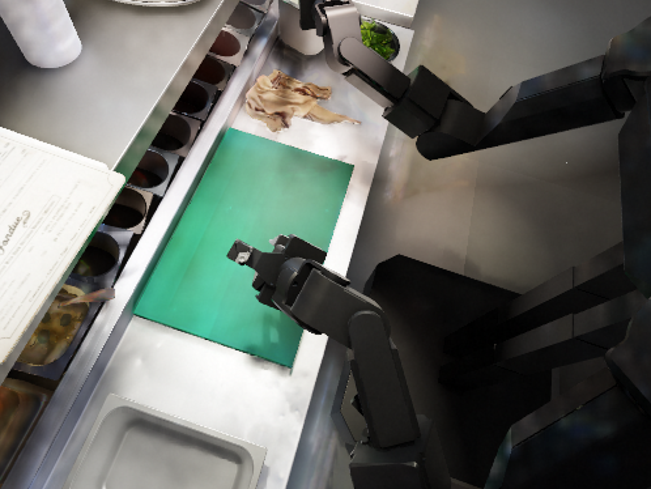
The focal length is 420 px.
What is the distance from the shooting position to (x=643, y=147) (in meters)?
0.52

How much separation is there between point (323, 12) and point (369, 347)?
59.4 centimetres

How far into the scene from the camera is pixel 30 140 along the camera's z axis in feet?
1.37

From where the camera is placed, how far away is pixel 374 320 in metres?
0.49

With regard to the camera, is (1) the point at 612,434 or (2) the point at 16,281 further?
(1) the point at 612,434

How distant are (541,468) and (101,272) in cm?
73.9

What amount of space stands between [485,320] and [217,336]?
0.71 m

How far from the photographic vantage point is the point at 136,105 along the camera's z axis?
0.47 m

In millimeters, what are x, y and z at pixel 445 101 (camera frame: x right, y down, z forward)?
(227, -276, 807)

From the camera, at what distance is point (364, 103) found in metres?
1.05

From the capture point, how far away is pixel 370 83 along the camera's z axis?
0.77m

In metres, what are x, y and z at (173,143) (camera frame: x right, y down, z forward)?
(-0.341, -0.227, 0.915)

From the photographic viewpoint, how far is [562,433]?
1.425 feet

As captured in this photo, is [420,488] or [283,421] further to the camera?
[283,421]

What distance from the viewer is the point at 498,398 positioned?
135.1cm

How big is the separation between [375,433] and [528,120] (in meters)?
0.53

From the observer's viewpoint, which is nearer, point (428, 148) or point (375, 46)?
point (428, 148)
